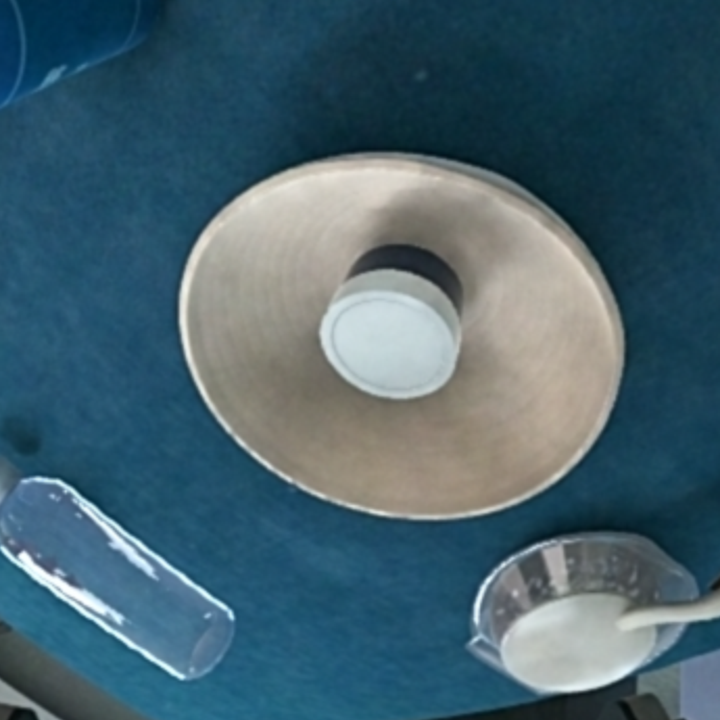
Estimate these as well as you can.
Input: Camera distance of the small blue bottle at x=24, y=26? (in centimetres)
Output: 11.5 cm
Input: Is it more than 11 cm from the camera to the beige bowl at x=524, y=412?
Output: yes
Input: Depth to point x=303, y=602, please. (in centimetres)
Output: 36.5 cm
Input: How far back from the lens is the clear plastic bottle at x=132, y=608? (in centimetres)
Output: 33.6 cm
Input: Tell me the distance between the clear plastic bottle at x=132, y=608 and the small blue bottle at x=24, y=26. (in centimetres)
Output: 31.6 cm
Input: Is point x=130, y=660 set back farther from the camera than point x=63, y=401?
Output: yes
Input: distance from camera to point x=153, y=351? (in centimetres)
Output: 26.4 cm
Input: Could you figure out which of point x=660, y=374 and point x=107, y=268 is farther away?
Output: point x=107, y=268
